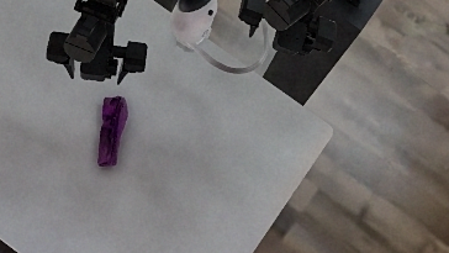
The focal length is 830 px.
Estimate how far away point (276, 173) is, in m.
1.779
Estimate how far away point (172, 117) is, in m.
1.788
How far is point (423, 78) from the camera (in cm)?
276.1
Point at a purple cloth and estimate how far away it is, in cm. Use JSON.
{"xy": [107, 136], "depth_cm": 171.2}
